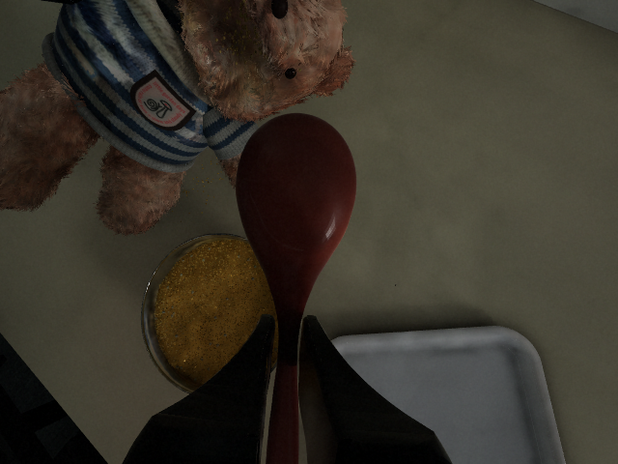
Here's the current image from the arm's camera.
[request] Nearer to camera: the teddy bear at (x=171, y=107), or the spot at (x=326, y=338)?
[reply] The spot at (x=326, y=338)
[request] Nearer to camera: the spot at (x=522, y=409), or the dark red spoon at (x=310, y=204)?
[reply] The dark red spoon at (x=310, y=204)
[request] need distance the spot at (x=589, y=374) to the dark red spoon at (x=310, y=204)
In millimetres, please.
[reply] 341 mm
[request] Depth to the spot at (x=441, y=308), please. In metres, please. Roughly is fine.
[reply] 0.29 m
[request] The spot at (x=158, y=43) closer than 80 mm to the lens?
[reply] No
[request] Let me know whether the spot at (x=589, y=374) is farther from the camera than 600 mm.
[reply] No
